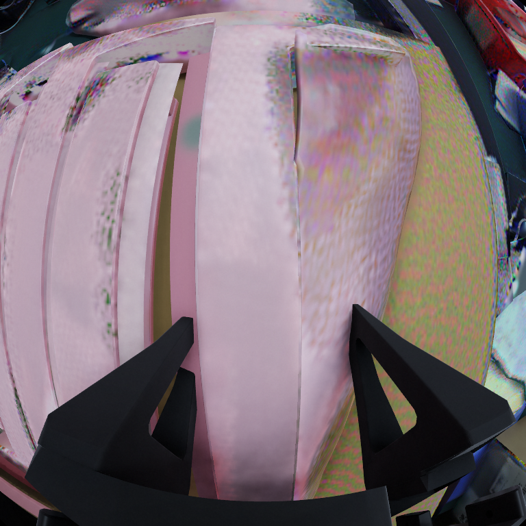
pixel 506,357 sideways distance from gripper:
291 mm to the right
end effector to pixel 506,357 axial:
17 mm
TCP lateral offset to pixel 2,168:
163 mm to the left
pixel 146,178 L-R distance from jaws:
53 mm to the left
camera-to-pixel 146,178 distance:
90 mm
forward gap from the gripper tips along the approach axis to pixel 2,168:
28 mm
